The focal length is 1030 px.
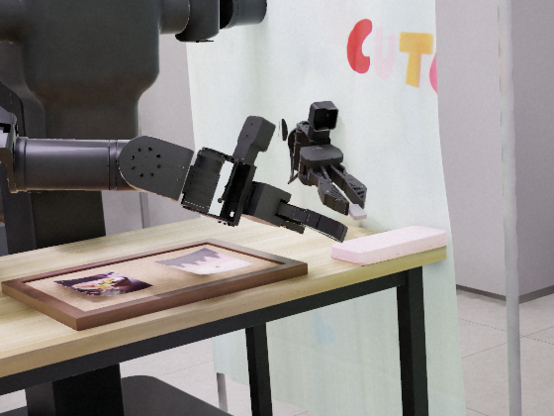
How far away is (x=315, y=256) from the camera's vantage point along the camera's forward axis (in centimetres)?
176.3

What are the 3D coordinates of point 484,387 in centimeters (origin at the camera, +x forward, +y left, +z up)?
(311.1, -62.7, -54.3)

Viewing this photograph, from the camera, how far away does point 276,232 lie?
6.486 ft

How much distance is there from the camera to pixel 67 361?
1.424m

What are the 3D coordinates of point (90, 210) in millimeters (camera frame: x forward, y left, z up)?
(2066, 372, -5)

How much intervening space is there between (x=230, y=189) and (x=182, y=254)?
227 mm

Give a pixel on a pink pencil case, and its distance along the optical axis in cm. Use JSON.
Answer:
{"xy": [348, 251], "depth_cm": 168.5}

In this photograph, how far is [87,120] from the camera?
72.51 inches

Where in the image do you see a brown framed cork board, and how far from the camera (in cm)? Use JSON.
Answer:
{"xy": [29, 293], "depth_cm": 156.9}

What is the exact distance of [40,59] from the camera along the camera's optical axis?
5.772ft

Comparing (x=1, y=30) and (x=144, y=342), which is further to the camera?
(x=1, y=30)

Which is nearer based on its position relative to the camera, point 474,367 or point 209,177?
point 209,177

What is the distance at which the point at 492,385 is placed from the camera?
3122 millimetres

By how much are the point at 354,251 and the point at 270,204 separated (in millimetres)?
187

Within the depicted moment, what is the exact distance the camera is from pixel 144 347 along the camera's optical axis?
149.2 cm

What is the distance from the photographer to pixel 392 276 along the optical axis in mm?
1756

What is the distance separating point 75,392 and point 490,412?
1325mm

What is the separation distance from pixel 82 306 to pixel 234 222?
0.852 ft
